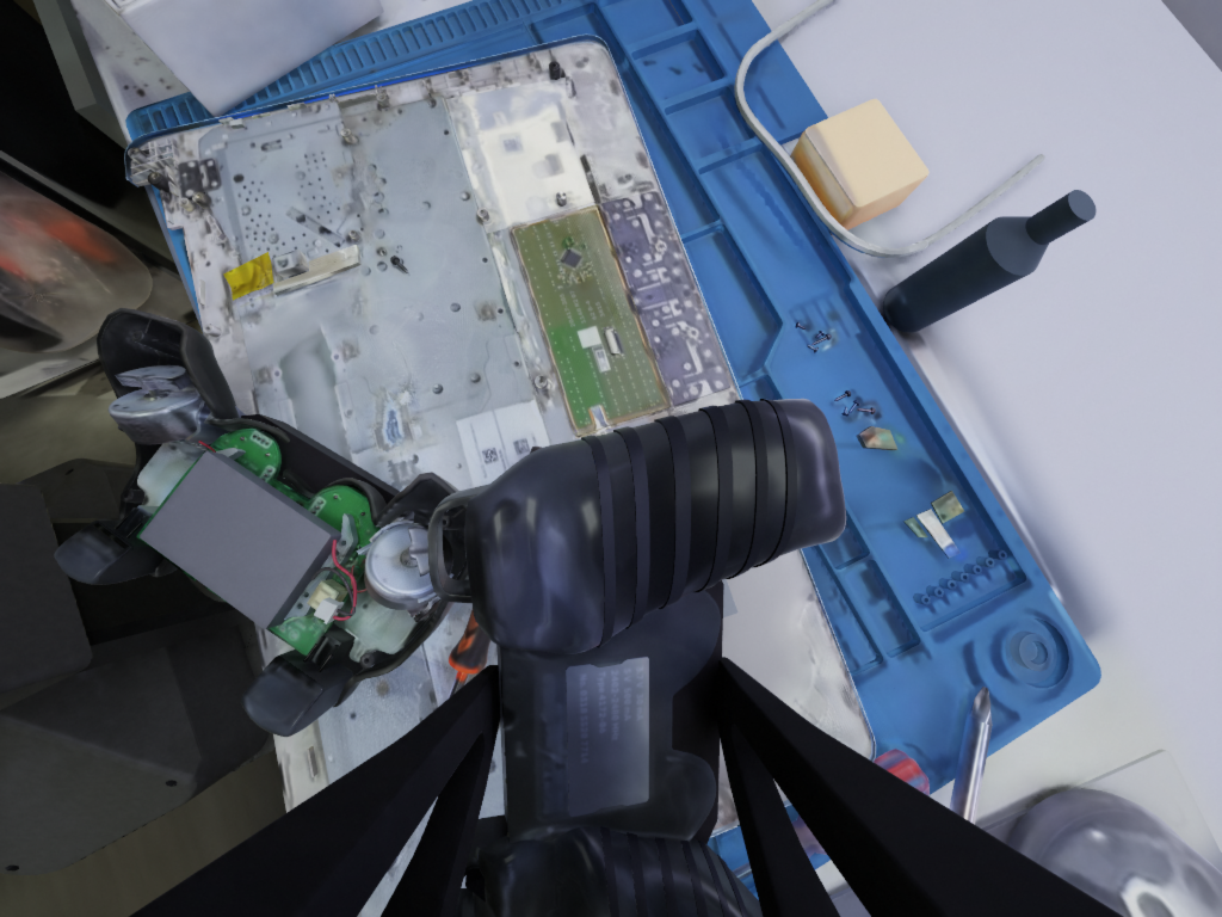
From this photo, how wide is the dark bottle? 2.6cm
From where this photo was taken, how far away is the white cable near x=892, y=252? 18.8cm
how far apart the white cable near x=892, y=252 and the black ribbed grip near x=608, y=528 21.3cm
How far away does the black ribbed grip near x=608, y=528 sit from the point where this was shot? 7.4cm
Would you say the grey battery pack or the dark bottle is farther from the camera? the dark bottle
